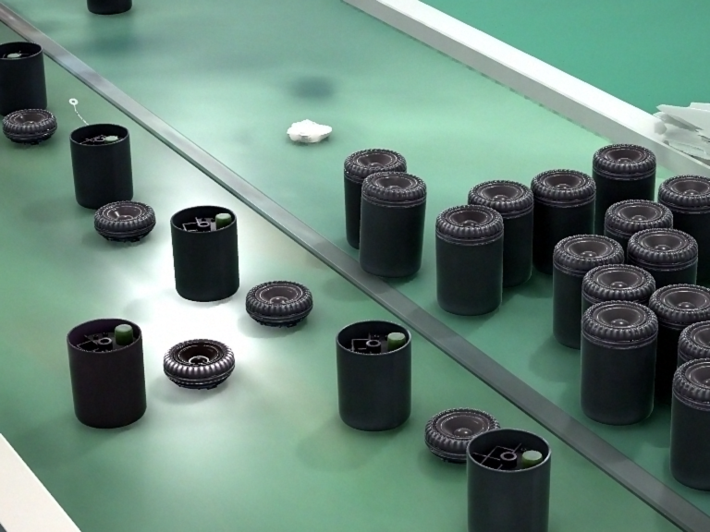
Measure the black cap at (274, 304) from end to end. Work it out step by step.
Real span ≈ 6.2 cm
Edges: (245, 304), (313, 304)
Span in the image = 313 - 245 = 68 px
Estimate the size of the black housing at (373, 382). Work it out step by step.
Real span ≈ 9.4 cm
Edges: (373, 319), (373, 431)
Span in the image = 431 - 319 = 112 px
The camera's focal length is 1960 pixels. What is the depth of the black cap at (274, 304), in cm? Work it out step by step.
Depth = focal length × real span / span in the image = 1960 × 6.2 / 68 = 178.7 cm
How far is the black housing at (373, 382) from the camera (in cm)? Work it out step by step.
Depth = focal length × real span / span in the image = 1960 × 9.4 / 112 = 164.5 cm
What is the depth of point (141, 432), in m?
1.61
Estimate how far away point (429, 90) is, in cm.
232.3
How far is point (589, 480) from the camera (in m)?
1.53
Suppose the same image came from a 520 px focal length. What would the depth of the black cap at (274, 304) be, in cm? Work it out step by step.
Depth = focal length × real span / span in the image = 520 × 6.2 / 68 = 47.4 cm
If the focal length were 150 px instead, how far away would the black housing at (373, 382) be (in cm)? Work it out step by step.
Depth = focal length × real span / span in the image = 150 × 9.4 / 112 = 12.6 cm
